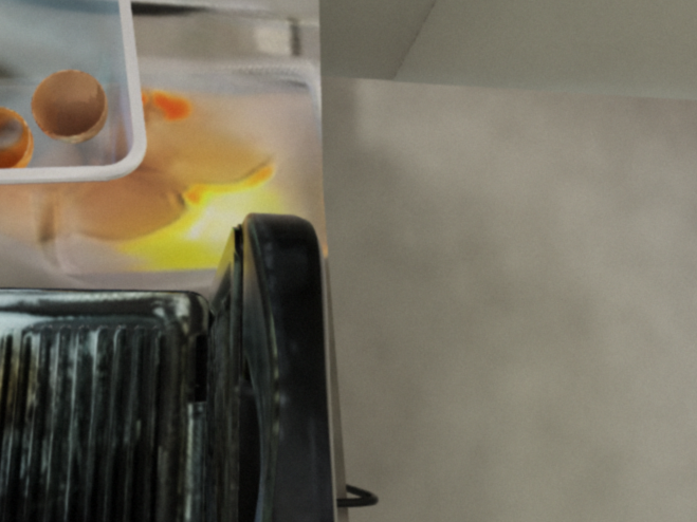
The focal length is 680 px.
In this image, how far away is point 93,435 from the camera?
333mm

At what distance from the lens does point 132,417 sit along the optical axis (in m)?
0.339

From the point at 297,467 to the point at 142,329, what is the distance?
0.707 feet

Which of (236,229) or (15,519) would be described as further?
(15,519)

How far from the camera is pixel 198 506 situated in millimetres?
336

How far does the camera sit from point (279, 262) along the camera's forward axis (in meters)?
0.194

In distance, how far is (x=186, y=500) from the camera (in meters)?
0.336

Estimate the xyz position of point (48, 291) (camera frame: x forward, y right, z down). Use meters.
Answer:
(0.346, -0.157, 0.016)

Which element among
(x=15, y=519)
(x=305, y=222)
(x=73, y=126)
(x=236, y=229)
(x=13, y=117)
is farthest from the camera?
(x=73, y=126)

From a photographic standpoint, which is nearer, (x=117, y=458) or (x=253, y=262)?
(x=253, y=262)

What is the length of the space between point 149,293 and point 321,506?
0.223m

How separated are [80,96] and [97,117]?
0.017 metres

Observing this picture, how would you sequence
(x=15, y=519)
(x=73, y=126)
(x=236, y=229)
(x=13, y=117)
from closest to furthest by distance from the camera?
(x=236, y=229) → (x=15, y=519) → (x=13, y=117) → (x=73, y=126)

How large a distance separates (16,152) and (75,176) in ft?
0.333

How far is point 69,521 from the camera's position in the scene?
0.321m

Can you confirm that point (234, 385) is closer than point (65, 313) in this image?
Yes

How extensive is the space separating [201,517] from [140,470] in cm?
3.8

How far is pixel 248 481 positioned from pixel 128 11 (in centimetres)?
26.5

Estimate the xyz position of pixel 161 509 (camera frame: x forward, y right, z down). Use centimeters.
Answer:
(33.5, -9.4, 12.4)

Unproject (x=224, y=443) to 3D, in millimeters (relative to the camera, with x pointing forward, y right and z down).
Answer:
(240, -44, 64)

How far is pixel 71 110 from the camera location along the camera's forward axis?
0.417 meters

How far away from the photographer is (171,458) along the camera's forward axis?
342 millimetres

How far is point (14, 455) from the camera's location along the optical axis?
0.323 meters
